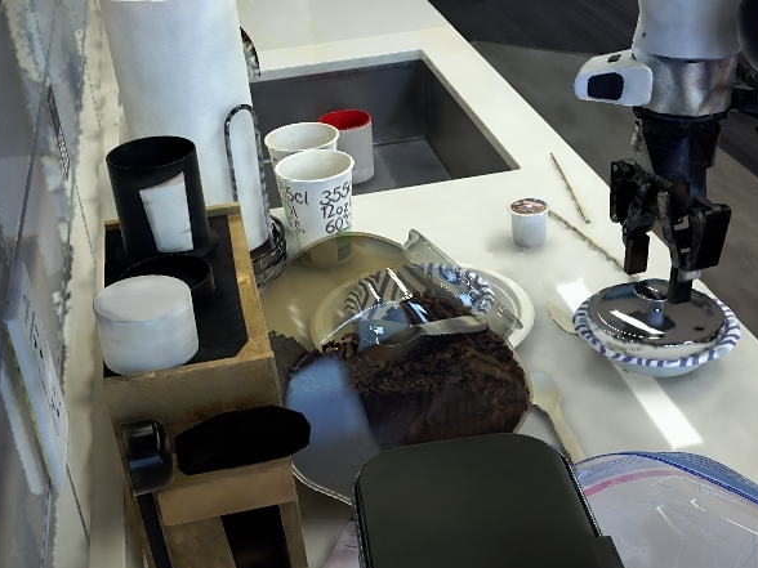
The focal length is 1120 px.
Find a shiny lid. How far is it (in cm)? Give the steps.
Location: (624, 331)
Opposite edges: (585, 319), (725, 319)
Span in the image = 725 - 585 = 140 px
True span ≈ 12.9 cm
Depth = focal length * true span / span in the image = 1120 * 12.9 / 140 = 103.2 cm
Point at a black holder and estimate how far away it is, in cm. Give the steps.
Location: (170, 223)
Opposite edges: (114, 204), (203, 194)
Span in the image = sqrt((203 - 114)^2 + (204 - 194)^2) = 90 px
True span ≈ 6.8 cm
Depth = focal length * true span / span in the image = 1120 * 6.8 / 90 = 84.6 cm
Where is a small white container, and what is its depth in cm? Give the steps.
Location: (160, 311)
Opposite edges: (98, 331), (194, 315)
Span in the image = sqrt((194 - 98)^2 + (331 - 315)^2) = 97 px
True span ≈ 6.3 cm
Depth = focal length * true span / span in the image = 1120 * 6.3 / 97 = 72.7 cm
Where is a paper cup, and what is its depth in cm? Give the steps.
Location: (324, 204)
Opposite edges: (286, 205), (351, 185)
Span in the image = sqrt((351 - 286)^2 + (205 - 185)^2) = 68 px
True span ≈ 7.7 cm
Depth = focal length * true span / span in the image = 1120 * 7.7 / 68 = 126.8 cm
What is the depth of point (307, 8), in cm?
223.6
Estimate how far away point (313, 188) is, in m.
1.214
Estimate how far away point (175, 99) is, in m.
1.126
